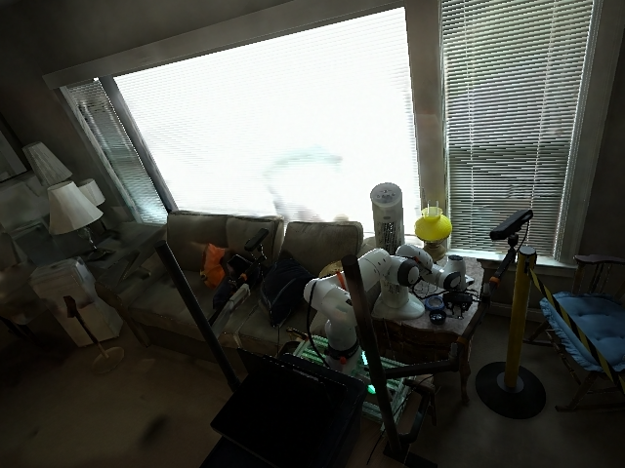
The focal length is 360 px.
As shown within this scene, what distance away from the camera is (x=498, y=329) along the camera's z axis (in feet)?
7.892

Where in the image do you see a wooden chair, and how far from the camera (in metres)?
(593, 377), 1.699 metres

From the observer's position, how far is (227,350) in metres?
2.437

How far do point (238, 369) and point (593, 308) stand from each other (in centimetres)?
216.8

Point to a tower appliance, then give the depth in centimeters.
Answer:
(391, 224), 161.2 centimeters

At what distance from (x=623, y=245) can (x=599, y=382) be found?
77.4cm

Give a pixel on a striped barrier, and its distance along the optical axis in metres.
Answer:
[614,377], 1.057 metres

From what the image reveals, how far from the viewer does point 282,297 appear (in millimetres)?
2220

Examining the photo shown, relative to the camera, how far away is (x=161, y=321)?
8.412 feet

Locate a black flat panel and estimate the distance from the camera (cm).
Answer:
(261, 420), 110.1 cm

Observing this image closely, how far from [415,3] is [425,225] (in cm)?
108.4

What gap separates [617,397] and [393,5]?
2342 millimetres

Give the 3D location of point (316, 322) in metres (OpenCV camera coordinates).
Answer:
(0.023, 0.471, 1.898)

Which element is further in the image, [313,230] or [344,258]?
[313,230]

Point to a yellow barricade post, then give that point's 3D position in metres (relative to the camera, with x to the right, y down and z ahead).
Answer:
(497, 390), at (1.039, 0.880, 1.997)

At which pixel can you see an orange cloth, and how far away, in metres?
(217, 254), 2.544 metres

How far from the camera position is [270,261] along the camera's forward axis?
255.8 cm

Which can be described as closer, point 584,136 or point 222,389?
point 584,136

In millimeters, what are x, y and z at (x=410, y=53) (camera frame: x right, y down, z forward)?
(500, -923, 1813)

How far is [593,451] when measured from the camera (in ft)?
5.614

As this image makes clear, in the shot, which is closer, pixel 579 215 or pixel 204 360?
pixel 579 215

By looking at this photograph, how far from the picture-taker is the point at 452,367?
906mm

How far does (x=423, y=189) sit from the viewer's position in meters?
2.204
